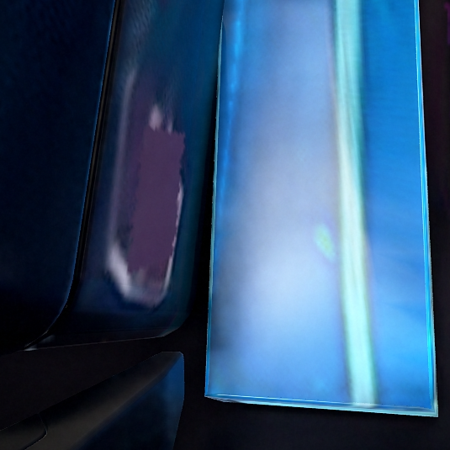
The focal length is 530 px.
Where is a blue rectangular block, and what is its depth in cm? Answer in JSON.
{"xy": [295, 37], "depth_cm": 14.0}
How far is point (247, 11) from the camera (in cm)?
14.4
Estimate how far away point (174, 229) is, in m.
0.112
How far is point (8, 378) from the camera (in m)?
0.132
